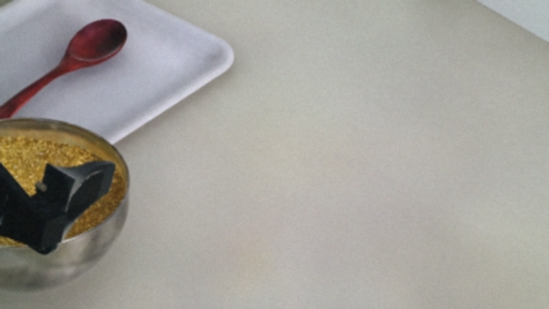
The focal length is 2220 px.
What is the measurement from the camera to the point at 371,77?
1.790 m

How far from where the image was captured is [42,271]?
4.917ft

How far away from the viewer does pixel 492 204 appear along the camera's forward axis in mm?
1662

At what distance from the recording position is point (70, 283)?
5.142 ft

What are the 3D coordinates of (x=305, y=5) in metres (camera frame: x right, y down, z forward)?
(0.026, -0.125, 1.872)

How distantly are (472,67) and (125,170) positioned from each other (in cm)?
37.5

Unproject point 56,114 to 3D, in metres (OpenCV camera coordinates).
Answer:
(-0.169, -0.031, 1.727)

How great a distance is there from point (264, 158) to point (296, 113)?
6.6 centimetres

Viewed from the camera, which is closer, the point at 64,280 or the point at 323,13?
the point at 64,280

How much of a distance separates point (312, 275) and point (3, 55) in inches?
14.13

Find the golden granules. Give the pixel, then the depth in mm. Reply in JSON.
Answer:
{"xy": [15, 167], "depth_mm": 1572}

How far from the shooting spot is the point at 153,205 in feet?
5.392

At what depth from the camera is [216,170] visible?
5.518 ft

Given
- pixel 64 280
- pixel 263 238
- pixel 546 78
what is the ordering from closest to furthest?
1. pixel 64 280
2. pixel 263 238
3. pixel 546 78

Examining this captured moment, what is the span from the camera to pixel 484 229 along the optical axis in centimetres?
163.7

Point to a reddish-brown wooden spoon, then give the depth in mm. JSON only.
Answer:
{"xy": [101, 41], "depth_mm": 1794}

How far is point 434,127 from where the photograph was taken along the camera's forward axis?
1738mm

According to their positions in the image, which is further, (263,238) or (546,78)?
(546,78)

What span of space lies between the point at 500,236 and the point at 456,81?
0.201 meters
